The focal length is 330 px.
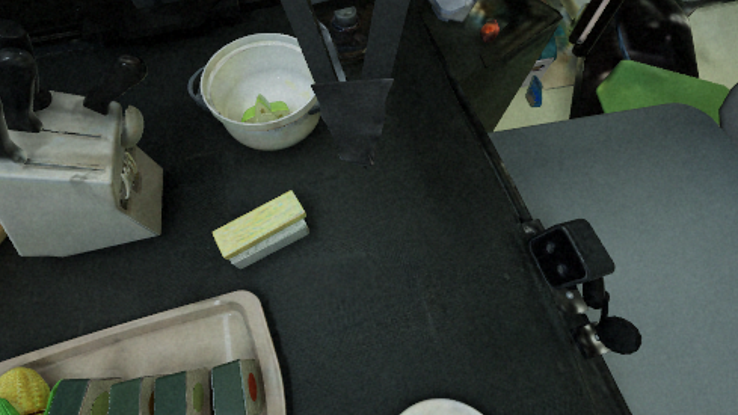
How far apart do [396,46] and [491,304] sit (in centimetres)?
24.8

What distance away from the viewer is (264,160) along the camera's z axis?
13.16 inches

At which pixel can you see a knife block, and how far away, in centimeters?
(47, 216), 22.4 centimeters

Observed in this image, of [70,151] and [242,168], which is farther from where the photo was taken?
[242,168]

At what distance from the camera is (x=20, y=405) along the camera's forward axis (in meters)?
0.220

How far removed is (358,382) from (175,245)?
20.2cm

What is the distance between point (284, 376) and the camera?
0.261 m

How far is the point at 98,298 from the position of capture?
0.913ft

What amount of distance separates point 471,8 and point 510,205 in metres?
0.552

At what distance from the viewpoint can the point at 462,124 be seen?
1.171 ft

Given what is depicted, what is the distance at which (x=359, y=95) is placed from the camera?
10.6cm

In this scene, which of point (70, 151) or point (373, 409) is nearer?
point (70, 151)

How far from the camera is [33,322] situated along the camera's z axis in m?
0.269

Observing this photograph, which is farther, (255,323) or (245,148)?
(245,148)

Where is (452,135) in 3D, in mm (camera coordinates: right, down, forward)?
(88, -79, 352)

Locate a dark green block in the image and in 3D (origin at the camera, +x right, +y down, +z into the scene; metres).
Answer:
(230, 385), at (-0.094, 0.119, 0.222)

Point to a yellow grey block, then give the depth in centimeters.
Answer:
(267, 248), 28.2 centimeters

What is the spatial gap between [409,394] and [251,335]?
131mm

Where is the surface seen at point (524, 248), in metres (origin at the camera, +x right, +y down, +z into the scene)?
(0.139, 0.036, 0.306)

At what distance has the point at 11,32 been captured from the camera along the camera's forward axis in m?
0.160
